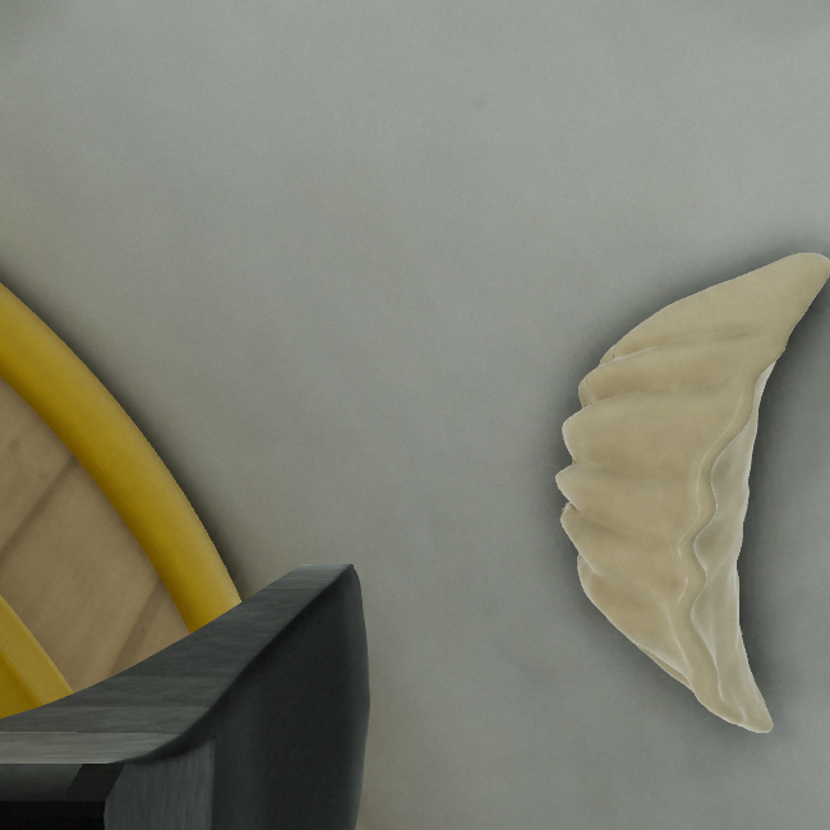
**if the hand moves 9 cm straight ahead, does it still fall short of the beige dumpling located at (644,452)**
No.

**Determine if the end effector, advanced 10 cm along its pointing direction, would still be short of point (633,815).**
No.

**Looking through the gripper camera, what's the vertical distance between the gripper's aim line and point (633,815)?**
Down 5.4 cm.

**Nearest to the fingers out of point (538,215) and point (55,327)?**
Point (538,215).

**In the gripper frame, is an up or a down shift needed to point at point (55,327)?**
Up.

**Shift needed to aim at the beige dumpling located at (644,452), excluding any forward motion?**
Left 0.1 cm, up 0.4 cm.

